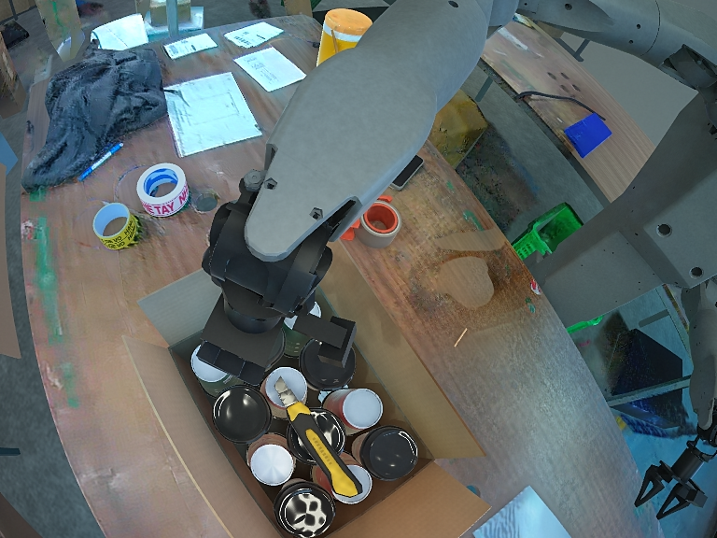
Operator: Tell me the distance from the camera to the blue rectangular block at (595, 127).
Robot: 53.1 in
Operator: How far away does the dark gray cloth at (87, 125) sit from the point where this was shot?
Robot: 26.2 in
Operator: Between the spot at (247, 490) and the white paper sheet at (207, 102), which is nearer the lens?
Robot: the spot at (247, 490)
Operator: Which object has the greater depth, the spot at (216, 134) or the spot at (155, 351)?
Robot: the spot at (216, 134)
Operator: I'd like the distance from the camera to the spot at (383, 141).
Robot: 8.2 in
Operator: The spot at (694, 77) — depth?
Robot: 13.3 in
